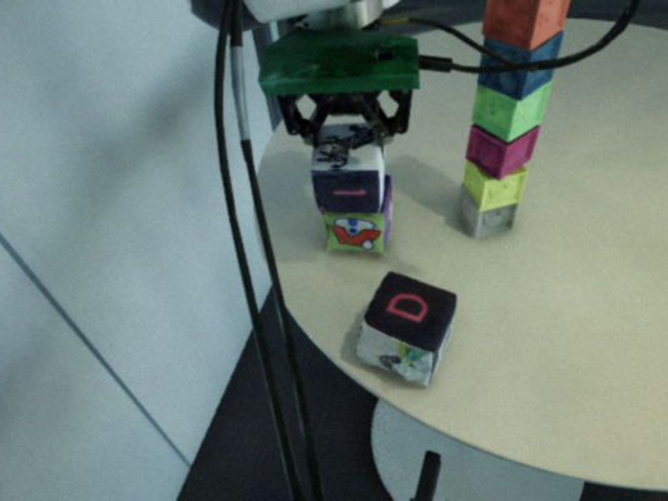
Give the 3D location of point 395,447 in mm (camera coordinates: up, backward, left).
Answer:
(-592, -1595, -183)

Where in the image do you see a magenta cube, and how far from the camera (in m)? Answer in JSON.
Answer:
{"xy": [489, 144], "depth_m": 0.620}

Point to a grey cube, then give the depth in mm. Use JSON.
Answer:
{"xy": [496, 221], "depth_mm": 702}

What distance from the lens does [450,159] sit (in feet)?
2.721

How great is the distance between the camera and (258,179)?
0.836 metres

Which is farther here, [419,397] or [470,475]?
[470,475]

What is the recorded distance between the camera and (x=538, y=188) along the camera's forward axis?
772mm

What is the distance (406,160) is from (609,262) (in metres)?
0.320

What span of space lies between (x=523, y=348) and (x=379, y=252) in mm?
211

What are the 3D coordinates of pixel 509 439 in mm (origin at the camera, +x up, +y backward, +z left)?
(-190, -541, -176)

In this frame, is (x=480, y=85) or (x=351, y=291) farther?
(x=351, y=291)

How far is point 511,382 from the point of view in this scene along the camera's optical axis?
580 mm

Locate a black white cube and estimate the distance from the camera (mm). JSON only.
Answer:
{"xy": [397, 306], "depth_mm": 555}

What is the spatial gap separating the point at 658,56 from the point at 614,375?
67.2 cm

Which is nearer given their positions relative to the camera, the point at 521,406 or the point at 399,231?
the point at 521,406

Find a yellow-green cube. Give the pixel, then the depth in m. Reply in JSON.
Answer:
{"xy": [513, 184], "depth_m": 0.656}

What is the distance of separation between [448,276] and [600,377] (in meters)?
0.202

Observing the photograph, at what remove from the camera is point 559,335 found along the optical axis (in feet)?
2.014

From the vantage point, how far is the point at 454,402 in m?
0.570

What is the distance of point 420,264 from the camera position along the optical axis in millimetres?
697

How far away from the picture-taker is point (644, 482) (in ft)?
1.659

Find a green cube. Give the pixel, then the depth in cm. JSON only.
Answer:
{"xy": [511, 124], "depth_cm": 57.5}

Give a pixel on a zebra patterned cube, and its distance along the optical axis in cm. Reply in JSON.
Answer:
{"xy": [350, 185], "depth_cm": 60.0}
